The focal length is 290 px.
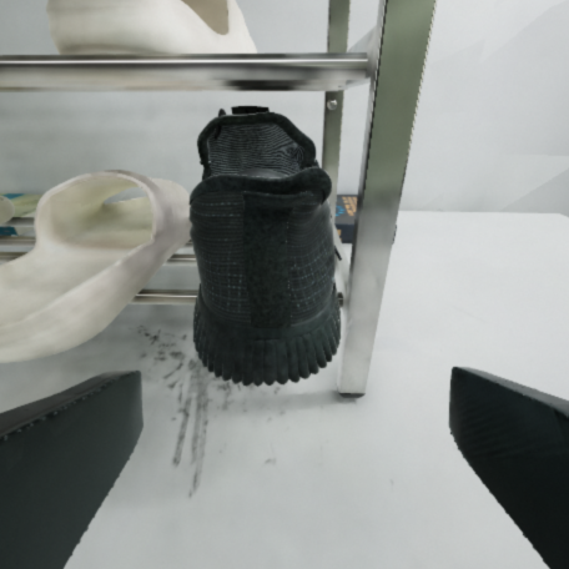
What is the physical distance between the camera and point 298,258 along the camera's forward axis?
0.14m

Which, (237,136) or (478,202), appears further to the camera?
(478,202)

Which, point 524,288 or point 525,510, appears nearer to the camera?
point 525,510

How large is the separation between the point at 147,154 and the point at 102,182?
1.309ft

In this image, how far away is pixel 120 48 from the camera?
0.15m

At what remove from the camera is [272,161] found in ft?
0.69

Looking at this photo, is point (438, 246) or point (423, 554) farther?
point (438, 246)

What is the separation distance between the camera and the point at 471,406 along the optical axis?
8.2 centimetres

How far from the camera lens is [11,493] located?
49 mm

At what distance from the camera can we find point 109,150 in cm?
57.8

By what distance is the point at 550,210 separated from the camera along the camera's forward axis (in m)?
0.60

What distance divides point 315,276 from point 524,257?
439 millimetres

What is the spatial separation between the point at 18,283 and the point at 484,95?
0.69 metres

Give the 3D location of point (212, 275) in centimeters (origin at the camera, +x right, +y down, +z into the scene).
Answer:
(-3.4, -0.5, 13.9)

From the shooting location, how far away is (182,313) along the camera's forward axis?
1.035 ft

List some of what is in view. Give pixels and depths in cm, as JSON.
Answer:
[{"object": "black shoe", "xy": [278, 288], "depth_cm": 13.1}, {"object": "cream clog", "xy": [61, 302], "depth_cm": 15.8}, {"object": "silver metal shoe rack", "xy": [388, 146], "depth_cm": 13.3}]

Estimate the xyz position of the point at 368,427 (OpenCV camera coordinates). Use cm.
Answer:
(5.8, 9.8, 20.9)

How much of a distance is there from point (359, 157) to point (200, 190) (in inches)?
20.43
